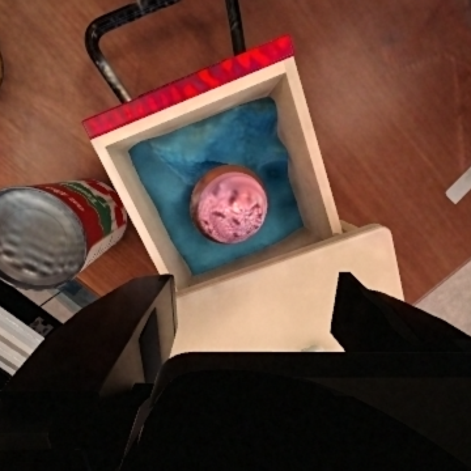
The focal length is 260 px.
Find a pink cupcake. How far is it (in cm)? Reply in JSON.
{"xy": [220, 215], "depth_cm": 14.6}
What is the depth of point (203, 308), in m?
0.147
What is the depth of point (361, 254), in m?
0.143
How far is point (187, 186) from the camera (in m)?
0.179
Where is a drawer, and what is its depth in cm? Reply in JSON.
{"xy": [141, 114], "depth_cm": 13.4}
